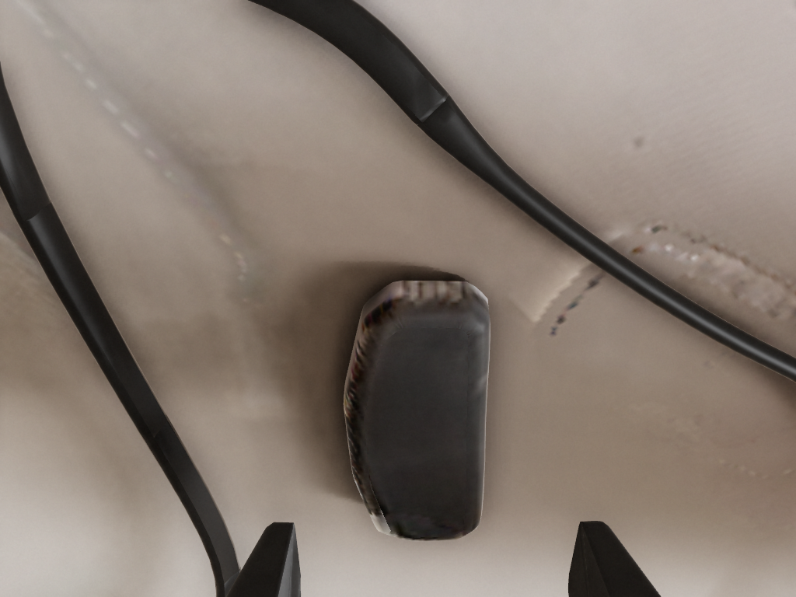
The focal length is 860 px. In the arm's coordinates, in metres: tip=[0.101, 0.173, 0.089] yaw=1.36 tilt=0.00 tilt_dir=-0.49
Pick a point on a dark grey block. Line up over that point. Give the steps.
Dark grey block: at (406, 455)
Spot straight below the gripper: (431, 450)
Gap right in the picture ≈ -0.004 m
Gap up in the picture ≈ -0.001 m
Picture right, in the arm's axes = (cos(yaw), sin(yaw)) = (cos(1.36), sin(1.36)) = (0.209, 0.978)
Picture up, in the arm's axes = (-sin(yaw), cos(yaw)) = (-0.978, 0.209)
Move = gap right × picture right + gap up × picture up = -0.004 × (0.209, 0.978) + (-0.001) × (-0.978, 0.209) = (0.000, -0.004) m
Goal = tip + move = (0.101, 0.173) + (0.000, -0.004) = (0.101, 0.169) m
Length of the move = √(0.000² + (-0.004)²) = 0.004 m
Lined up before moving (within 0.02 m)? 0.004 < 0.02, so yes
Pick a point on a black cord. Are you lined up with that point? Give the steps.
Black cord: at (420, 96)
Spot straight below the gripper: (431, 450)
Gap right in the picture ≈ -0.003 m
Gap up in the picture ≈ 0.059 m
Picture right, in the arm's axes = (cos(yaw), sin(yaw)) = (cos(1.36), sin(1.36)) = (0.209, 0.978)
Picture up, in the arm's axes = (-sin(yaw), cos(yaw)) = (-0.978, 0.209)
Move = gap right × picture right + gap up × picture up = -0.003 × (0.209, 0.978) + 0.059 × (-0.978, 0.209) = (-0.058, 0.009) m
Goal = tip + move = (0.101, 0.173) + (-0.058, 0.009) = (0.043, 0.182) m
Length of the move = √((-0.058)² + 0.009²) = 0.059 m
Lined up (within 0.02 m)? 0.059 ≥ 0.02, so no
